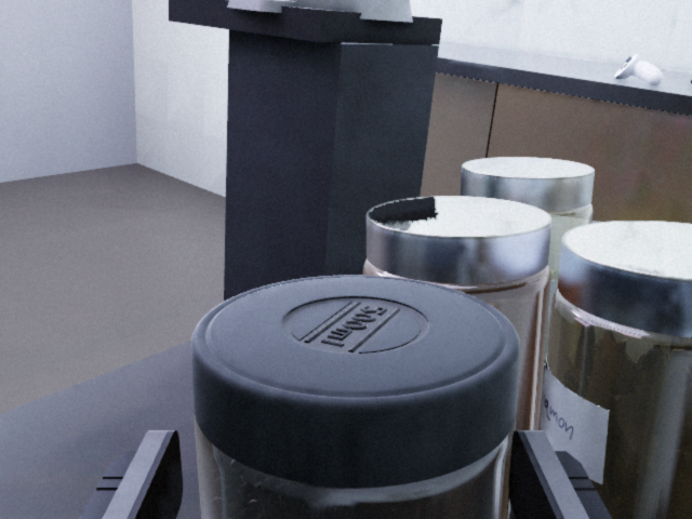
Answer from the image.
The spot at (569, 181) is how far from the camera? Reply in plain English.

About 36.9 centimetres.

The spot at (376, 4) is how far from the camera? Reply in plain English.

About 56.2 centimetres.

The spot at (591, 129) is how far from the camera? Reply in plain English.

About 141.8 centimetres.

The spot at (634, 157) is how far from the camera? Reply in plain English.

About 137.4 centimetres.

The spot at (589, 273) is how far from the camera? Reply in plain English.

About 22.1 centimetres.

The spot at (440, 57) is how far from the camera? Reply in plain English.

About 161.6 centimetres.

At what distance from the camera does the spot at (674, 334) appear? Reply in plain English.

It's roughly 20.5 centimetres from the lens.

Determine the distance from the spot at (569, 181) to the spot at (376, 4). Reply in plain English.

Straight line: 27.5 centimetres.

